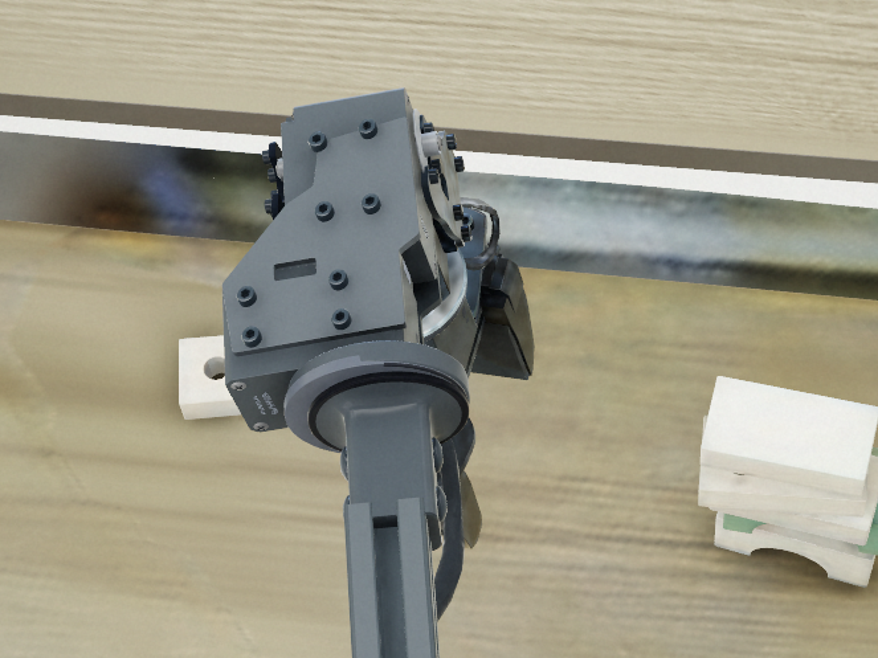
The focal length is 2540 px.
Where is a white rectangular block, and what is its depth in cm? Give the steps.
Location: (808, 423)
Edge pixels: (707, 419), (871, 452)
Size in pixels = √((871 - 707)² + (452 - 419)²) = 167 px
Actual size ≈ 5.8 cm
Distance from the camera = focal length × actual size / size in pixels = 2540 × 5.8 / 167 = 88.2 cm
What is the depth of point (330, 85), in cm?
92.7
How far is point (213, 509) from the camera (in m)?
0.996
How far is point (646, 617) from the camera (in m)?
0.968
